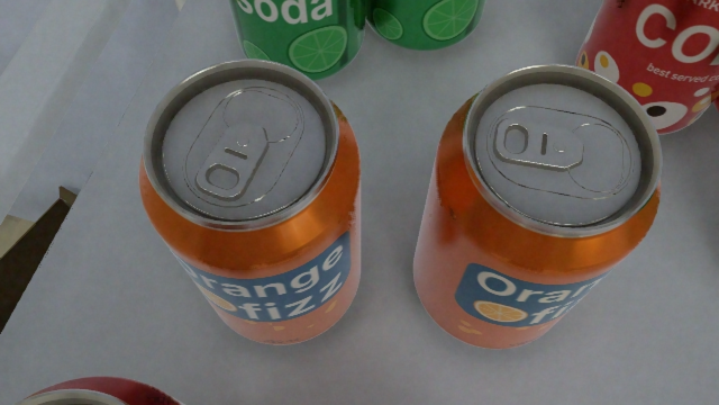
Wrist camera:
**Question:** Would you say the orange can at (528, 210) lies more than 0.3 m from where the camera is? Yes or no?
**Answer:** no

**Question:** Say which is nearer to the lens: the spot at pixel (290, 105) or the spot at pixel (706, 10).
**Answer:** The spot at pixel (290, 105) is closer to the camera.

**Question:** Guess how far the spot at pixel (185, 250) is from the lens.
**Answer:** It's roughly 0.172 m from the lens.

